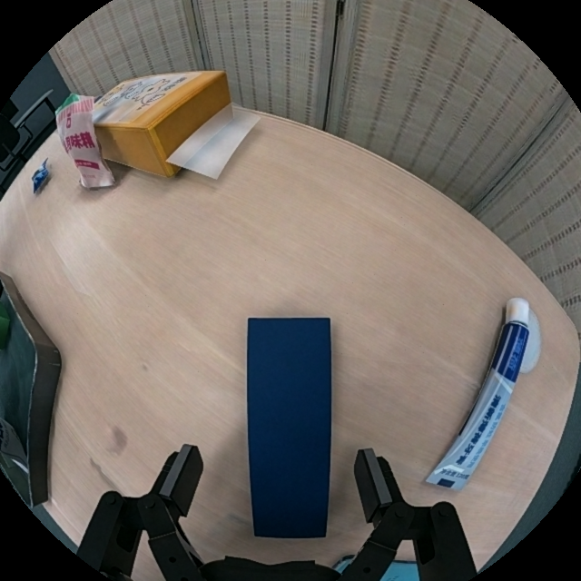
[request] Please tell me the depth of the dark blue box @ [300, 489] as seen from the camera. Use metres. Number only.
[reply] 0.111
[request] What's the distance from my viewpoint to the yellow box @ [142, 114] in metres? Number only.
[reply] 0.158
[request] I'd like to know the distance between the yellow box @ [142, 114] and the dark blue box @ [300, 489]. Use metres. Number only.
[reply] 0.346
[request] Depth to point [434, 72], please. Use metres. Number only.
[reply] 0.237
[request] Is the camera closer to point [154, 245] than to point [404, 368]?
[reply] no
